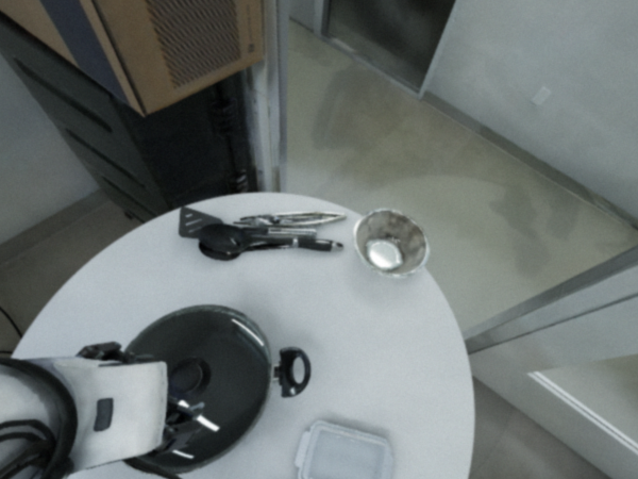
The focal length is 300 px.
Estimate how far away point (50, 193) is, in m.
1.239
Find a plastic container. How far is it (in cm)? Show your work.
Pixel: (366, 460)
Endpoints: (306, 452), (390, 473)
Size in the image = √((390 - 306)² + (473 - 452)²) = 87 px
Actual size ≈ 15.0 cm
Depth = focal length × actual size / size in the image = 300 × 15.0 / 87 = 51.7 cm
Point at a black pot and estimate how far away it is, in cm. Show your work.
Pixel: (288, 383)
Endpoints: (291, 396), (294, 347)
Size in the image = √((294 - 291)² + (396 - 347)²) = 49 px
Actual size ≈ 8.2 cm
Depth = focal length × actual size / size in the image = 300 × 8.2 / 49 = 50.2 cm
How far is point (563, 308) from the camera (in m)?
0.825
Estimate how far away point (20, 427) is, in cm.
17.6
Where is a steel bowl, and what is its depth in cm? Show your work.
Pixel: (382, 248)
Endpoints: (353, 243), (429, 243)
Size in the image = 429 - 353 = 76 px
Actual size ≈ 19.8 cm
Depth = focal length × actual size / size in the image = 300 × 19.8 / 76 = 78.2 cm
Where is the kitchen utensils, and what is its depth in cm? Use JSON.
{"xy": [185, 220], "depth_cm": 68.2}
